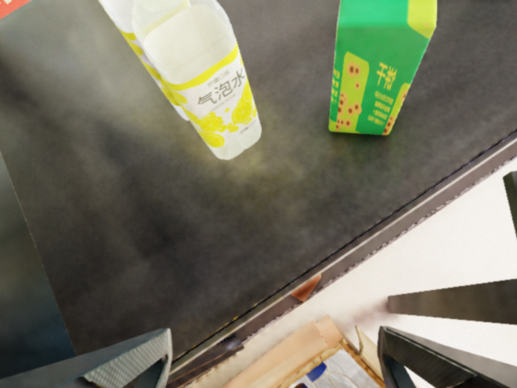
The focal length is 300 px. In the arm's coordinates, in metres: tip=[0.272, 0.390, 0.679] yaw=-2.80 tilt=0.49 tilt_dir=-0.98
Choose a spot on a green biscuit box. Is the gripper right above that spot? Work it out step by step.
Green biscuit box: pixel (371, 70)
Going straight down, the gripper lands at: (307, 313)
Gap right in the picture ≈ 0.062 m
Gap up in the picture ≈ 0.170 m
Picture right, in the arm's axes = (cos(yaw), sin(yaw)) = (cos(-2.80), sin(-2.80)) = (-0.942, -0.335)
Picture up, in the arm's axes = (-sin(yaw), cos(yaw)) = (0.335, -0.942)
Move = gap right × picture right + gap up × picture up = 0.062 × (-0.942, -0.335) + 0.170 × (0.335, -0.942) = (-0.001, -0.181) m
Goal = tip + move = (0.272, 0.390) + (-0.001, -0.181) = (0.271, 0.209) m
Distance to move = √((-0.001)² + (-0.181)²) = 0.181 m
Lined up (within 0.02 m)? 0.181 ≥ 0.02, so no
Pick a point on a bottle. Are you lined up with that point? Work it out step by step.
Bottle: pixel (203, 57)
Going straight down, the gripper lands at: (307, 313)
Gap right in the picture ≈ -0.043 m
Gap up in the picture ≈ 0.160 m
Picture right, in the arm's axes = (cos(yaw), sin(yaw)) = (cos(-2.80), sin(-2.80)) = (-0.942, -0.335)
Picture up, in the arm's axes = (-sin(yaw), cos(yaw)) = (0.335, -0.942)
Move = gap right × picture right + gap up × picture up = -0.043 × (-0.942, -0.335) + 0.160 × (0.335, -0.942) = (0.094, -0.136) m
Goal = tip + move = (0.272, 0.390) + (0.094, -0.136) = (0.366, 0.254) m
Distance to move = √(0.094² + (-0.136)²) = 0.165 m
Lined up (within 0.02 m)? 0.165 ≥ 0.02, so no
